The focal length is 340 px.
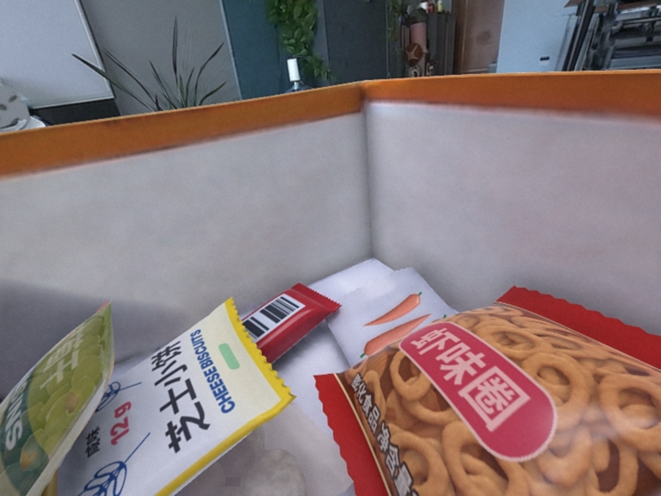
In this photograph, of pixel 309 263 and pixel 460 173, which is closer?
pixel 460 173

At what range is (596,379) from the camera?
0.064 metres

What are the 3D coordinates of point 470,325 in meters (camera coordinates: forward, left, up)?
(0.091, -0.038, -0.021)

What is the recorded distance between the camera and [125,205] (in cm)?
14.2

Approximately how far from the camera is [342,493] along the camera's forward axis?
0.349ft

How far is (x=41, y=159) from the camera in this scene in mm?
123

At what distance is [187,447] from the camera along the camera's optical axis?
0.299 feet

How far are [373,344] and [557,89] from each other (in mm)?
111

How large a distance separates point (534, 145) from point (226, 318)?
12.7cm

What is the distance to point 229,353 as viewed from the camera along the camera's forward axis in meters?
0.118

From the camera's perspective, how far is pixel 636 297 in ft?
0.337

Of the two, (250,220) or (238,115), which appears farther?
(250,220)

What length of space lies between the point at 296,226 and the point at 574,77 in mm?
134

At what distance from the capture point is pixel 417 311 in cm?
15.5

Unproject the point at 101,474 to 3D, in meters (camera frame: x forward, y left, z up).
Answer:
(0.091, 0.062, -0.061)

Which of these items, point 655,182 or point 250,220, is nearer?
point 655,182

